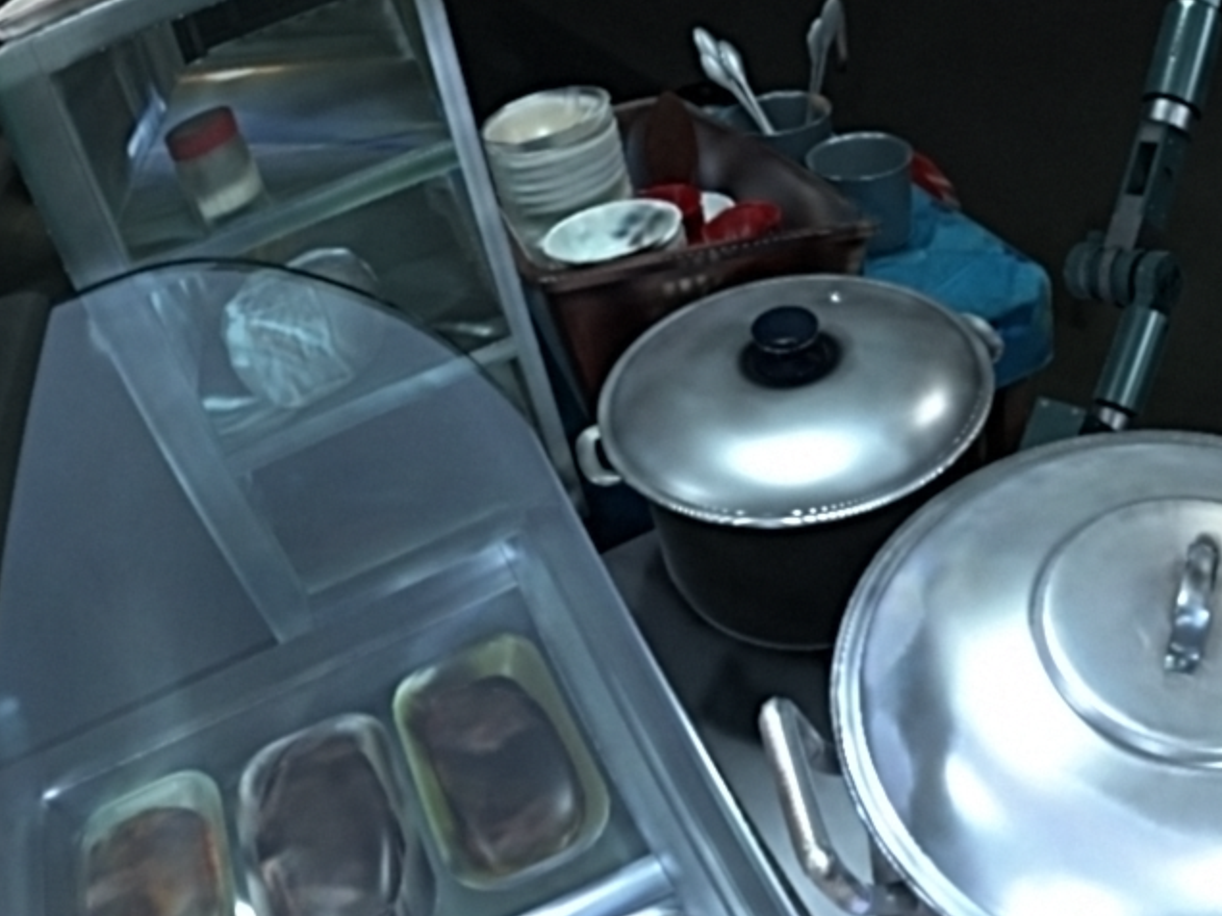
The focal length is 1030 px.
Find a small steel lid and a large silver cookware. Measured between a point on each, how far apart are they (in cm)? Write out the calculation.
Small steel lid: at (786, 437), depth ~ 79.2 cm
Large silver cookware: at (1221, 786), depth ~ 40.2 cm
Offset in the image plane ~ 23.4 cm
Depth offset = 79.2 - 40.2 = 39.0 cm
Total distance = sqrt(offset in the image plane**2 + depth offset**2) = sqrt(23.4**2 + 39.0**2) = 45.5 cm
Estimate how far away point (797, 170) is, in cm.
115.8
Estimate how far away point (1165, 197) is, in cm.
77.8
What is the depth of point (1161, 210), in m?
0.778
